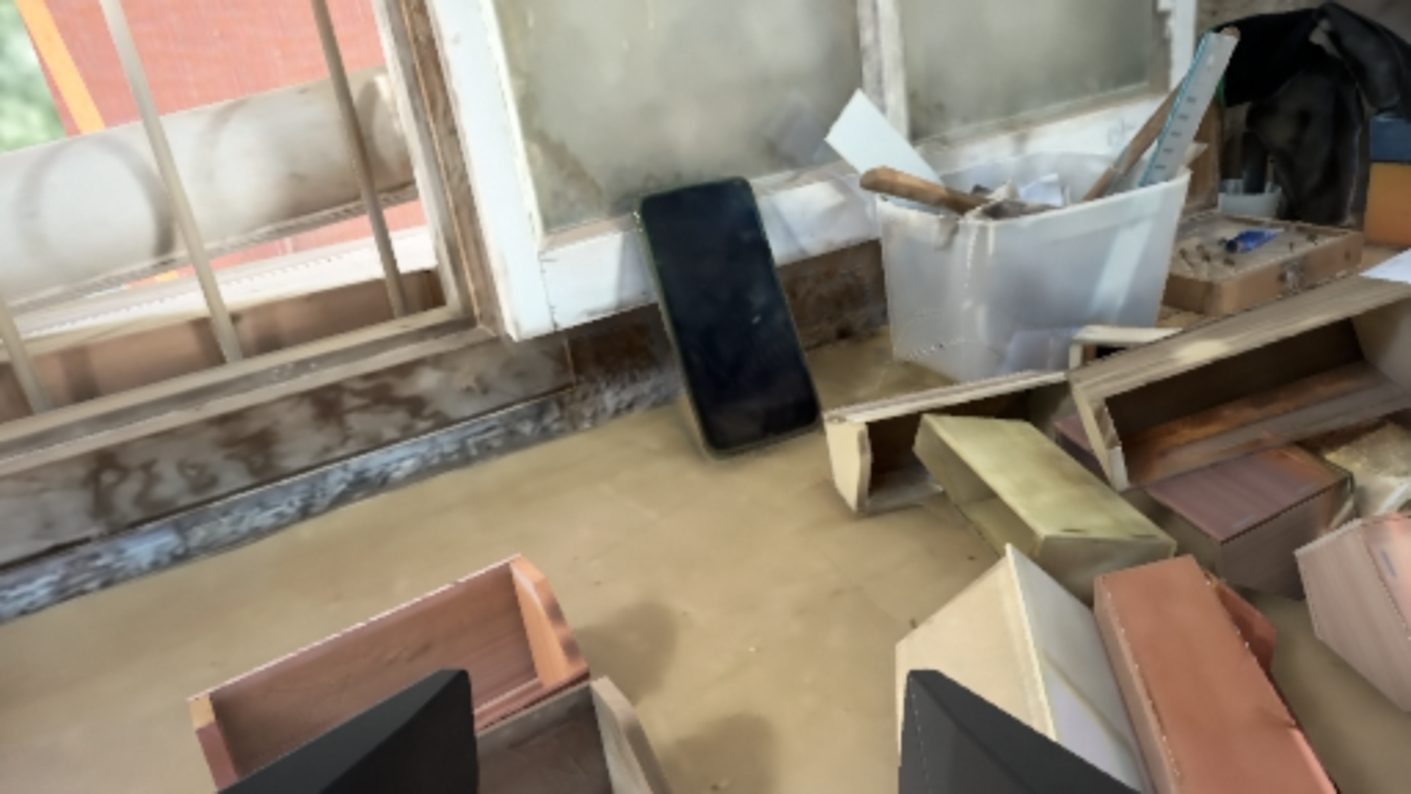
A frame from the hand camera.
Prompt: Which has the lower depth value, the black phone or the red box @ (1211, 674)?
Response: The red box

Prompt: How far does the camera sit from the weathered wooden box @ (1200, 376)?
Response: ~41.7 cm

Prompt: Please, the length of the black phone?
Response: ~16.6 cm

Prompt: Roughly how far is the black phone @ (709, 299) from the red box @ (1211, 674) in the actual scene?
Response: ~35.0 cm

